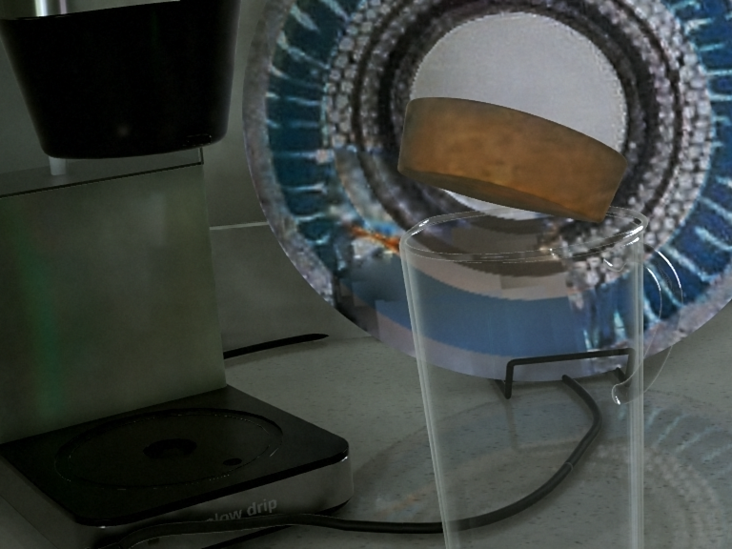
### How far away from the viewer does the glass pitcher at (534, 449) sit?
67.2 cm

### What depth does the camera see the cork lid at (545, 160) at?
63.6 cm

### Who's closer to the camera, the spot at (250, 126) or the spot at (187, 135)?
The spot at (187, 135)

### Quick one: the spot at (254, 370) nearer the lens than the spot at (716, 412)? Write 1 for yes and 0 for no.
0

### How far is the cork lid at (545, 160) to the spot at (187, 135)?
23.6 cm

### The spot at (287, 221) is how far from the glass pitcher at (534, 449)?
44.8 cm

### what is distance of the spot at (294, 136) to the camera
110.4 cm

